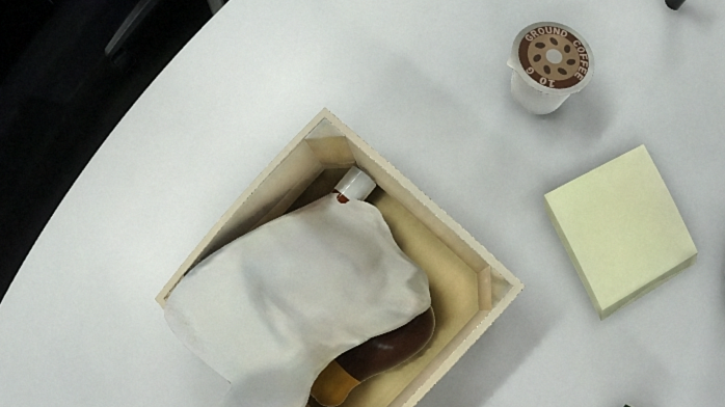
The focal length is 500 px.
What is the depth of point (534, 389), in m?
0.29
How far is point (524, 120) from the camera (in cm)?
30.1
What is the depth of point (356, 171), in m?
0.28
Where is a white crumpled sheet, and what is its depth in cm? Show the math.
Location: (283, 295)
Endpoints: (242, 235), (334, 359)
Span in the image = sqrt((334 - 242)^2 + (359 - 235)^2) = 154 px
Actual span: about 7.8 cm
Depth = focal length * actual span / span in the image = 500 * 7.8 / 154 = 25.3 cm
